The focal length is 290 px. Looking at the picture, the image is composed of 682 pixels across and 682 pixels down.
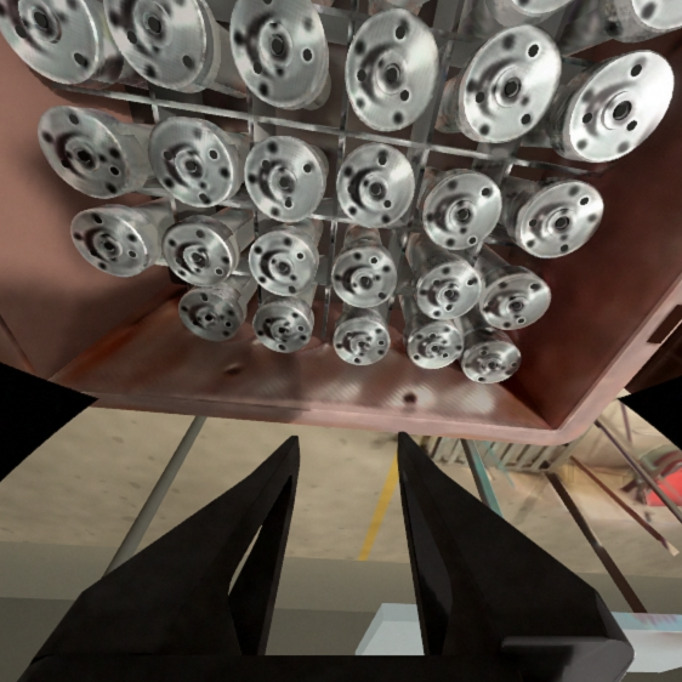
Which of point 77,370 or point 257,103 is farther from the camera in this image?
point 77,370

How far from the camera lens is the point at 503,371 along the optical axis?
0.184 meters

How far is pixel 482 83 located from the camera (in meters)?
0.102

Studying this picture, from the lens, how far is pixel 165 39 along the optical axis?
4.06 inches

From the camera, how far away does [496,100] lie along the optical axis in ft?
0.338

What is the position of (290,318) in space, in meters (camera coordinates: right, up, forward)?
(-0.029, 0.015, 0.173)

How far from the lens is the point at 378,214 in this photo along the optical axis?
134 millimetres

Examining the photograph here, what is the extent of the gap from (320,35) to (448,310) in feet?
0.432

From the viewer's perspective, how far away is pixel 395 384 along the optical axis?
0.191 meters

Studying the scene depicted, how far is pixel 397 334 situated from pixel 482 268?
0.273ft

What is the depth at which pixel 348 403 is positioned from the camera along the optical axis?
0.175 metres

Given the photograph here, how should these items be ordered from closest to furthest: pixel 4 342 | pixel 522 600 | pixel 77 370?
pixel 522 600 < pixel 4 342 < pixel 77 370

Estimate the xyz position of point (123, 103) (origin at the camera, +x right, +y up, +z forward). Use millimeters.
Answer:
(-135, 151, 181)

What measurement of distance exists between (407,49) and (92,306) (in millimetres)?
216

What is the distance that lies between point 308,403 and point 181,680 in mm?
130

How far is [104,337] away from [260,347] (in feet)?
0.323

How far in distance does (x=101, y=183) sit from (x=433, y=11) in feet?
0.653

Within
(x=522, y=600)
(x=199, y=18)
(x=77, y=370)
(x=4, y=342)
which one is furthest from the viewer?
(x=77, y=370)

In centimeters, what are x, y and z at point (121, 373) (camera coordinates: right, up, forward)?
(-12.6, -1.7, 17.9)

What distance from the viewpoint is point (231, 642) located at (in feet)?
0.225

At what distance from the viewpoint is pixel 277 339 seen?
183 millimetres

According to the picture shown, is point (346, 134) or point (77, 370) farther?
point (77, 370)
